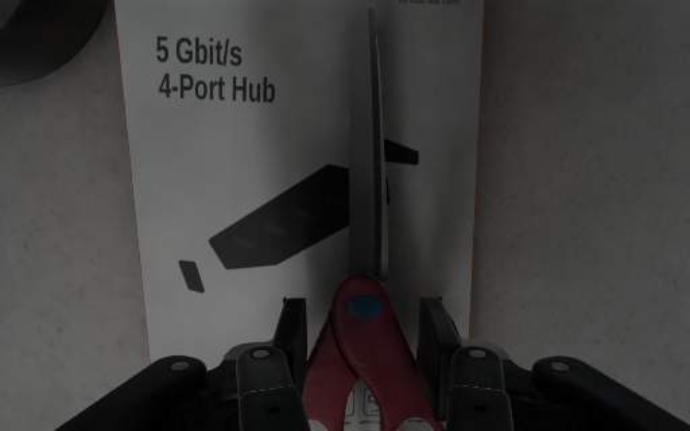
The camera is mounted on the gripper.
Taking depth into account, the point at (414, 362) and the red scissors @ (372, 326) are 19 mm apart.
In camera coordinates, the point at (217, 8) has a depth of 166 mm.
Given the point at (667, 379) and the point at (448, 166), the farther one from the lens is the point at (667, 379).
The depth of the red scissors @ (372, 326) is 159 mm.
